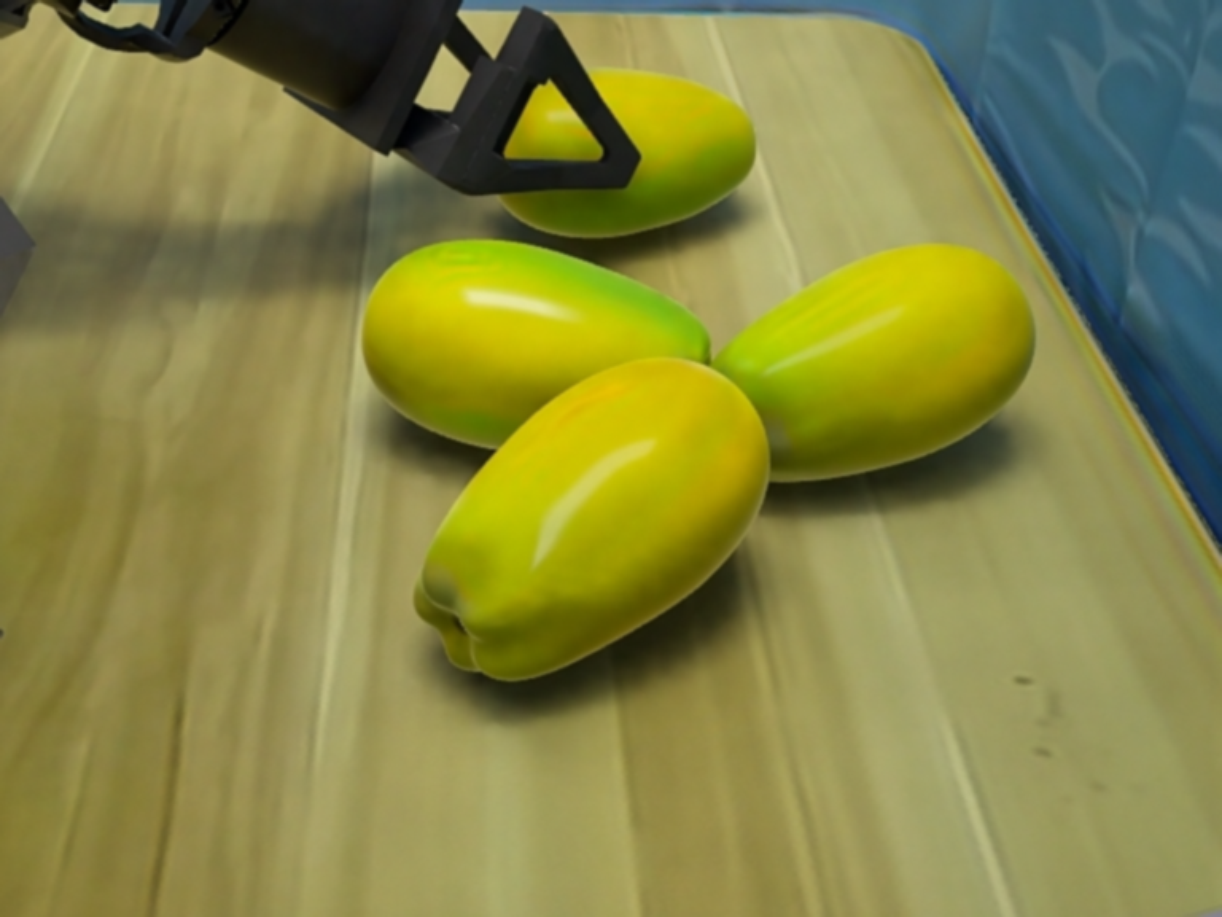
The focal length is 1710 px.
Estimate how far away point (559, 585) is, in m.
0.45
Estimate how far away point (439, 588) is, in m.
0.45
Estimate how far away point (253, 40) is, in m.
0.59
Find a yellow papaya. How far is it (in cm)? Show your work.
Position in the image: (603, 554)
Edge pixels: (436, 629), (750, 404)
Size in pixels = sqrt((750 - 436)^2 + (629 - 404)^2) = 386 px
Physical size: about 10.8 cm
Depth = focal length * physical size / size in pixels = 1710 * 10.8 / 386 = 47.8 cm
